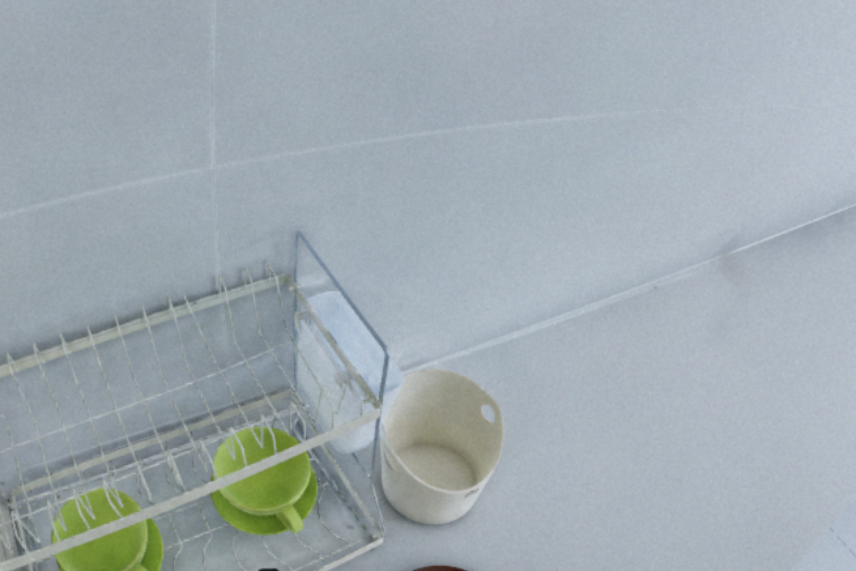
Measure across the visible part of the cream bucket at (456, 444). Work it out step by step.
True size ≈ 18.9 cm
Opposite edges: (404, 515), (470, 380)
Size in pixels = √((470 − 404)² + (515 − 380)²) = 150 px
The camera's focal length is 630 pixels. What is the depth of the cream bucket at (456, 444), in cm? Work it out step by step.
Depth = focal length × true size / size in pixels = 630 × 18.9 / 150 = 79.4 cm
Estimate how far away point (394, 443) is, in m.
0.797
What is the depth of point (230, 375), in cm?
70.7
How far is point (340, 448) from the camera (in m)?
0.659
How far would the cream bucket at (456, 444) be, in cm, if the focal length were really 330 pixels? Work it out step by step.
Depth = focal length × true size / size in pixels = 330 × 18.9 / 150 = 41.6 cm
